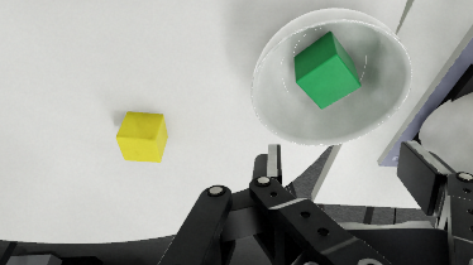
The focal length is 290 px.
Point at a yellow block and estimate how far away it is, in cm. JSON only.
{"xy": [138, 134], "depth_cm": 37.4}
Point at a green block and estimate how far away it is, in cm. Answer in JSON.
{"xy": [337, 71], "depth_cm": 28.6}
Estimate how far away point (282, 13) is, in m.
0.301
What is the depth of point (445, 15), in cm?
30.9
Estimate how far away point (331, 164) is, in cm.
51.0
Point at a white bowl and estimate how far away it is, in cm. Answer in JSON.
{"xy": [381, 73], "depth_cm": 31.5}
